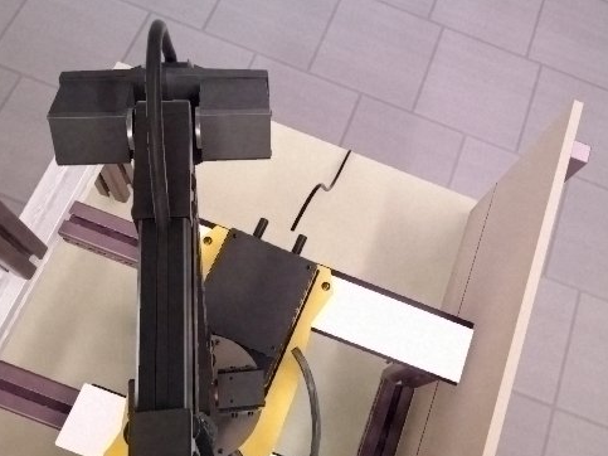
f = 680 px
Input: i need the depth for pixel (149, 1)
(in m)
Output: 1.87
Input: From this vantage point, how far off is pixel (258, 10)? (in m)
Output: 1.89
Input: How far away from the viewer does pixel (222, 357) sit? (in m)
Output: 0.57
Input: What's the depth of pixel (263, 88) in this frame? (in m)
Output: 0.35
